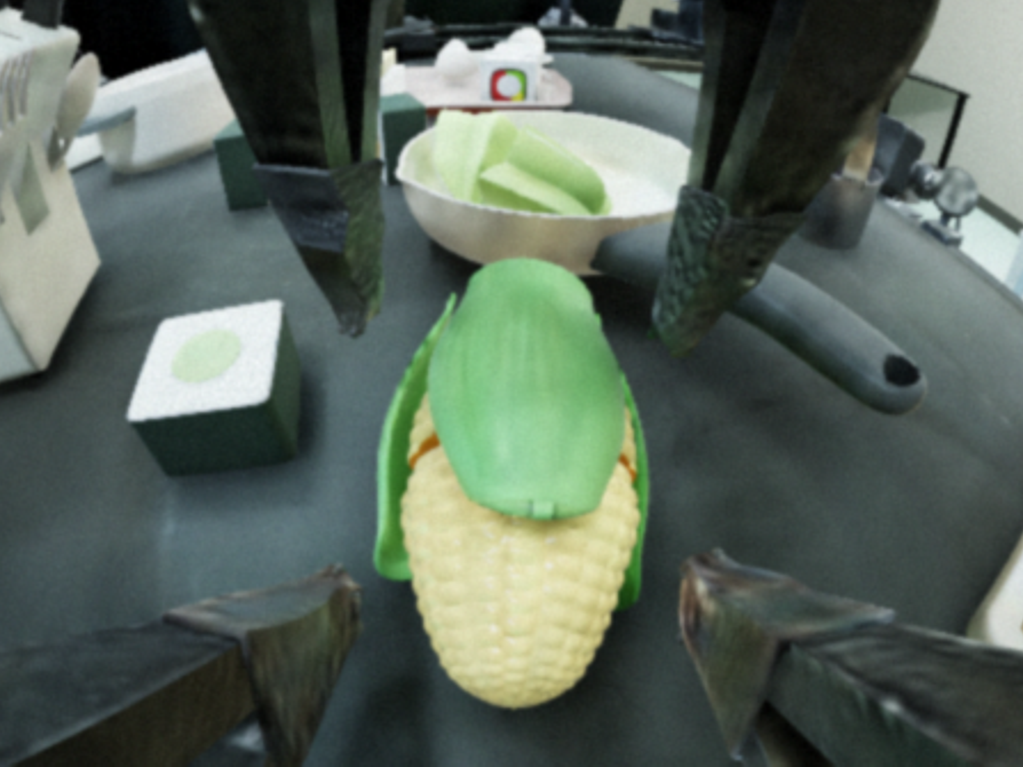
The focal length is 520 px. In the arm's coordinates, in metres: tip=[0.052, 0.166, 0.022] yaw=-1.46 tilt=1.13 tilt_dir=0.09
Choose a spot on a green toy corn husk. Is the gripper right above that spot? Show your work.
Green toy corn husk: at (504, 351)
Where the gripper would land: (516, 622)
Error right in the image ~ -0.003 m
Error up in the image ~ 0.026 m
Image right, in the arm's axes = (cos(yaw), sin(yaw)) = (cos(-1.46), sin(-1.46)) = (0.111, -0.994)
Image up, in the arm's axes = (-sin(yaw), cos(yaw)) = (0.994, 0.111)
Move = error right * image right + error up * image up = -0.003 * (0.111, -0.994) + 0.026 * (0.994, 0.111) = (0.026, 0.006) m
Goal = tip + move = (0.052, 0.166) + (0.026, 0.006) = (0.078, 0.172) m
Distance to move = sqrt(0.026**2 + 0.006**2) = 0.027 m
Lined up (within 0.02 m)? 0.027 >= 0.02, so no
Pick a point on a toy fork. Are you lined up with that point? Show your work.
Toy fork: at (17, 127)
Where the gripper would land: (516, 622)
Error right in the image ~ -0.145 m
Error up in the image ~ 0.067 m
Image right, in the arm's axes = (cos(yaw), sin(yaw)) = (cos(-1.46), sin(-1.46)) = (0.111, -0.994)
Image up, in the arm's axes = (-sin(yaw), cos(yaw)) = (0.994, 0.111)
Move = error right * image right + error up * image up = -0.145 * (0.111, -0.994) + 0.067 * (0.994, 0.111) = (0.051, 0.152) m
Goal = tip + move = (0.052, 0.166) + (0.051, 0.152) = (0.103, 0.318) m
Distance to move = sqrt(0.051**2 + 0.152**2) = 0.160 m
Lined up (within 0.02 m)? 0.160 >= 0.02, so no
